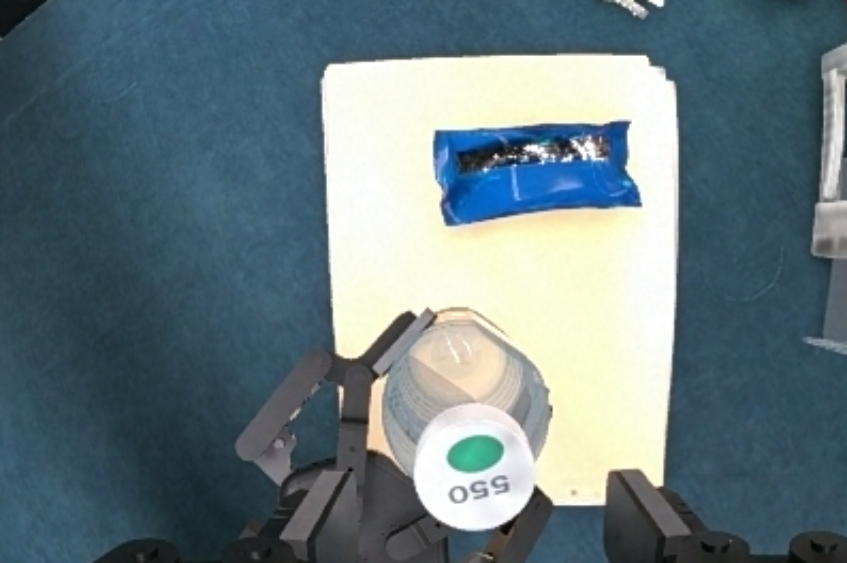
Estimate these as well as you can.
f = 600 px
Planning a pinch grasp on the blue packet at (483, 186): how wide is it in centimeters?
~5.1 cm.
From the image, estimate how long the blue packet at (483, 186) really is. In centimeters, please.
~12.3 cm.
